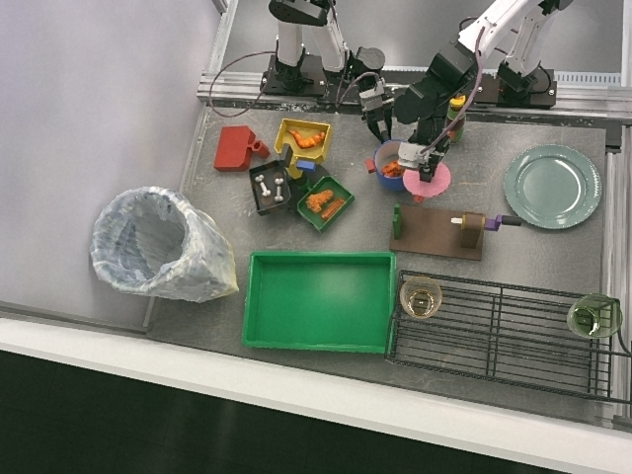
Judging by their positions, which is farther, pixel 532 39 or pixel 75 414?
pixel 75 414

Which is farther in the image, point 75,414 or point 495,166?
point 75,414

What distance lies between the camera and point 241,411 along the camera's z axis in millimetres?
1978

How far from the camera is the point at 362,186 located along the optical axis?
1.323 m

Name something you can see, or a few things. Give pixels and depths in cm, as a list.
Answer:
- basket [288,151]: 114.5 cm
- black wire rack [396,304]: 102.9 cm
- green tray [294,289]: 127.9 cm
- grey green plate [546,177]: 122.2 cm
- white trash liner [148,260]: 128.7 cm
- brown stand [408,234]: 124.5 cm

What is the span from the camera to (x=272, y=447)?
75.37 inches

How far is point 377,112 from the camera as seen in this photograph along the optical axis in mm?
1233

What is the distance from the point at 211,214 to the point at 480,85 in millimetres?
814

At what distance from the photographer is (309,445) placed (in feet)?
6.193

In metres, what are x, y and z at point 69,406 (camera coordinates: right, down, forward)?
(-1.076, 0.740, 2.139)

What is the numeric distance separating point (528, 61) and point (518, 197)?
0.321 meters

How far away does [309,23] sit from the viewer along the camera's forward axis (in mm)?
1061

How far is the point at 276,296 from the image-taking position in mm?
1284

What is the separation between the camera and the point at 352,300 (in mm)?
1239

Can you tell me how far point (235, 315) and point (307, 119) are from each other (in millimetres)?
590

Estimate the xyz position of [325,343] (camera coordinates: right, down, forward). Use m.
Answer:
(0.023, 0.265, 1.224)

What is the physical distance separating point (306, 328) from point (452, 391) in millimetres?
379
